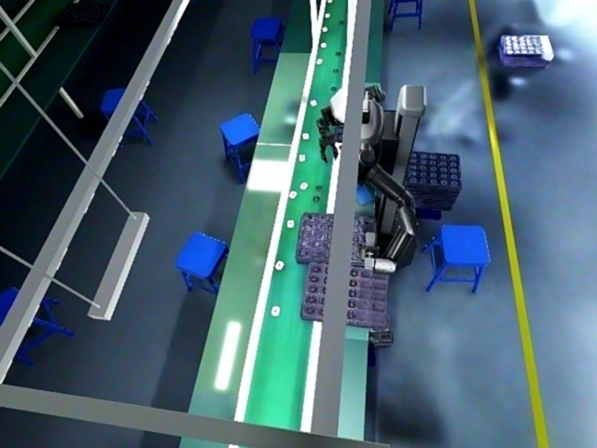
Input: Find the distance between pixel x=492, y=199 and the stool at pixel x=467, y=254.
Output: Approximately 0.94 m
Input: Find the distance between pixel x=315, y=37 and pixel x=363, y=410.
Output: Approximately 2.71 m
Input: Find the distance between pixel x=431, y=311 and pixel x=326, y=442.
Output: Approximately 2.19 m
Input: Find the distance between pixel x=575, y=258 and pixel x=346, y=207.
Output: Approximately 2.52 m
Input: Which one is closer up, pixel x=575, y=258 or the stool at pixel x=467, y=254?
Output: The stool at pixel x=467, y=254
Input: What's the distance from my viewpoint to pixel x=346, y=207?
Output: Approximately 1.14 m
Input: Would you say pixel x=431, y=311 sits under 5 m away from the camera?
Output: Yes
